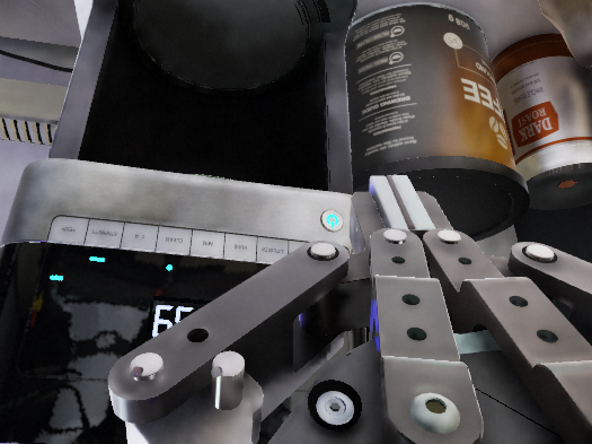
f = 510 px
Pixel [223, 42] lies ahead of the gripper tips, along the gripper axis, by two hundred ninety-five millimetres.
In gripper coordinates, the vertical delta from the gripper's pointing axis to pixel [223, 42] is six millimetres up.
The along-axis distance from the fingertips to pixel [452, 116] works out to two hundred thirty millimetres.
With respect to the fingers, pixel [452, 116] is located on the right.
The side of the gripper that pixel [537, 163] is on is the right.
